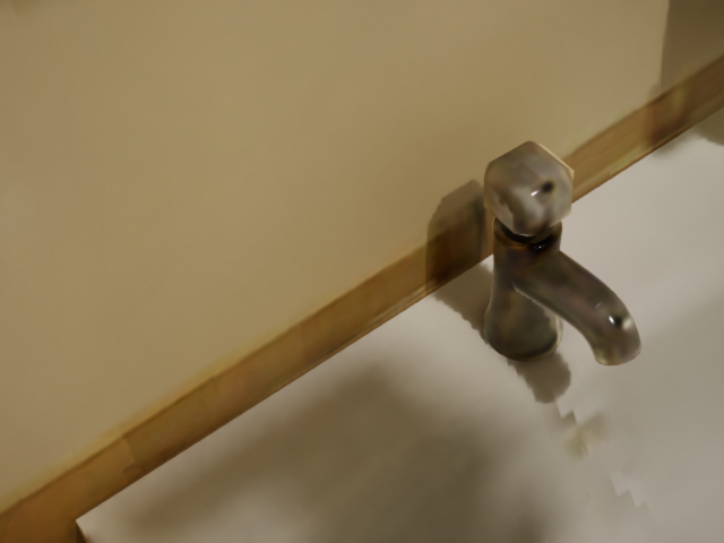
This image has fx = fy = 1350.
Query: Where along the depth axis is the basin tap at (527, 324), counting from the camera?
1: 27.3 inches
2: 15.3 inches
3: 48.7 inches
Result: 1
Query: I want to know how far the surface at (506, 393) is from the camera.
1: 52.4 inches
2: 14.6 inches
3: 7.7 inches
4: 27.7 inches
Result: 4
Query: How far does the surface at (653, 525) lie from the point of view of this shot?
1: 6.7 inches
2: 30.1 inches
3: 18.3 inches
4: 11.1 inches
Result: 2
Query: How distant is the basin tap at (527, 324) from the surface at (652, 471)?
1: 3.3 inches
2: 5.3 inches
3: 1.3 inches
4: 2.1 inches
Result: 2
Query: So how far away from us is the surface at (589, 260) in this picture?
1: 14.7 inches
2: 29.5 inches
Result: 2
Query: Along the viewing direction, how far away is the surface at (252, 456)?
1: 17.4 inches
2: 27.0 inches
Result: 2
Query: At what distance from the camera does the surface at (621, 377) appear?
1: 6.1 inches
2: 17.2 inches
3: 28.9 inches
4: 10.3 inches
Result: 3
